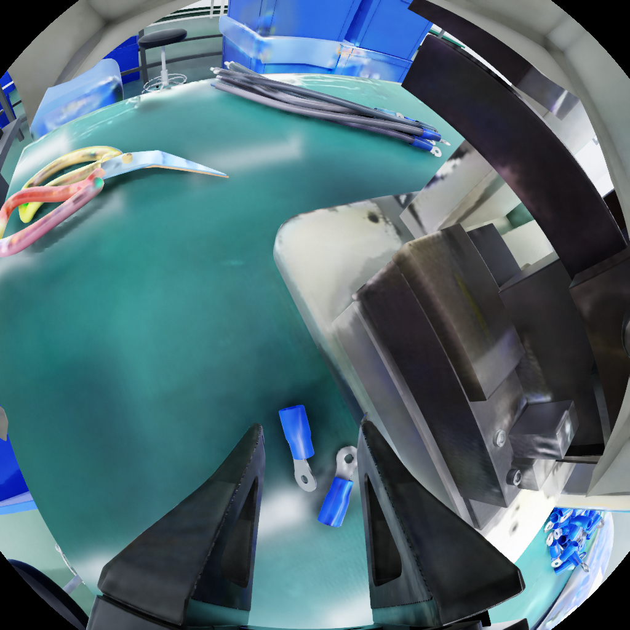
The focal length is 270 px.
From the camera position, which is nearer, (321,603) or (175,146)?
(321,603)

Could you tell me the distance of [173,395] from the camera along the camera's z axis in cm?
11.7

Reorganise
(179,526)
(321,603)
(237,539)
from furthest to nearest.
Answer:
(321,603)
(237,539)
(179,526)

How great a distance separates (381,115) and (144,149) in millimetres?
214

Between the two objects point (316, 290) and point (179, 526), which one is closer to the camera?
point (179, 526)

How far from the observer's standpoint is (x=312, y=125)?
20.8 cm

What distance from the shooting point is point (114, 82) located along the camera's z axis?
723 mm

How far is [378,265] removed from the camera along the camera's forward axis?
0.495 ft

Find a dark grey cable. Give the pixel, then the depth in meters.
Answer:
[346,103], 0.193 meters

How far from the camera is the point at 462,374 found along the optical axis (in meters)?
0.074

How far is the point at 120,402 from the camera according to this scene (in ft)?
0.352

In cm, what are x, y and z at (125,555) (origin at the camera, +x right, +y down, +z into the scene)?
(-3.6, 4.6, 2.8)

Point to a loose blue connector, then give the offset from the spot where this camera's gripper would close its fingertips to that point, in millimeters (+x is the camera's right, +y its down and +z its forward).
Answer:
(300, 424), offset (-5, 5, 20)

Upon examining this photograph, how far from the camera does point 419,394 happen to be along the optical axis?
0.312ft

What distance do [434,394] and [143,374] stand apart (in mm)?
132

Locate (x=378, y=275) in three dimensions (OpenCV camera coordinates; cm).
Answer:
(2.2, -1.4, 9.2)

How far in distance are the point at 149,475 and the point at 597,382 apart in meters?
0.176

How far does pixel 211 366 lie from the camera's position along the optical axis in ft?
0.414

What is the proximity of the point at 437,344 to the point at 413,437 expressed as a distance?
0.156 feet
